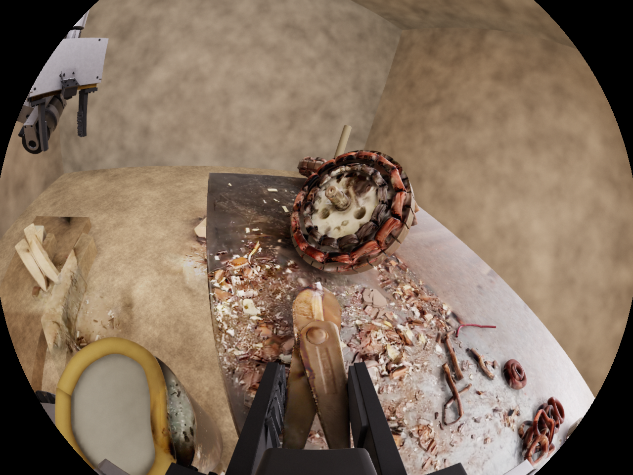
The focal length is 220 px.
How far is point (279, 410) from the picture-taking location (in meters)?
0.09

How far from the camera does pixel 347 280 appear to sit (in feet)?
0.85

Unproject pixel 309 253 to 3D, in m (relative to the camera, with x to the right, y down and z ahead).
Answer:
(-0.008, 0.017, 0.238)

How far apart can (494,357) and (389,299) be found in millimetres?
177

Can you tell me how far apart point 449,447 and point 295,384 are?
0.15m

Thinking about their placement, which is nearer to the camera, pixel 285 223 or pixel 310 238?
pixel 310 238

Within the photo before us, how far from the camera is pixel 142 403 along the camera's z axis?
253mm

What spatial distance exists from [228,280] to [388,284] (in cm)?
19.4

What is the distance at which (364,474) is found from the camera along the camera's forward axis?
23 millimetres

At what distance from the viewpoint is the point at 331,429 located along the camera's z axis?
0.09m

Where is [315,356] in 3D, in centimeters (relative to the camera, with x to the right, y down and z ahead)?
(-0.1, 7.6, 12.7)

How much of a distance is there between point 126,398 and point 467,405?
1.867ft

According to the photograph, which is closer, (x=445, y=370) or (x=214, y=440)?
(x=445, y=370)

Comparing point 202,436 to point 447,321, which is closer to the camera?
point 447,321

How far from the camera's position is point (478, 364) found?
0.18 meters

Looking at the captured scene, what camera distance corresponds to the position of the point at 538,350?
209 millimetres

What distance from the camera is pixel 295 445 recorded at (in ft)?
0.26
